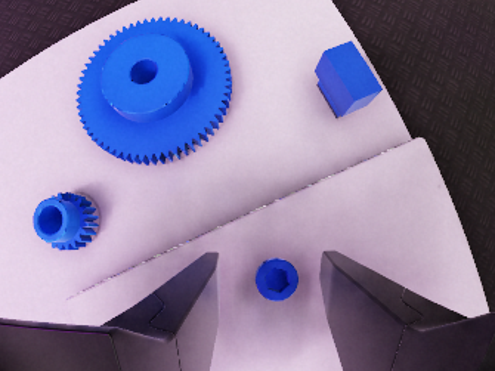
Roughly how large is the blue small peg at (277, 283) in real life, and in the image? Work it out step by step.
Physical size ≈ 1.3 cm
Edge pixels: (277, 257), (277, 301)
Size in pixels = 301 - 257 = 44 px
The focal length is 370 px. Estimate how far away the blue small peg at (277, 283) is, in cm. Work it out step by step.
Depth = focal length · physical size / size in pixels = 370 · 1.3 / 44 = 10.9 cm
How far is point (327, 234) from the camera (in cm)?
12.4
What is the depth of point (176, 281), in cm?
8.4
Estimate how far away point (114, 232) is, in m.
0.14
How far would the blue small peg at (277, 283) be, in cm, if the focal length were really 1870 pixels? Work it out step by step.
Depth = focal length · physical size / size in pixels = 1870 · 1.3 / 44 = 55.2 cm
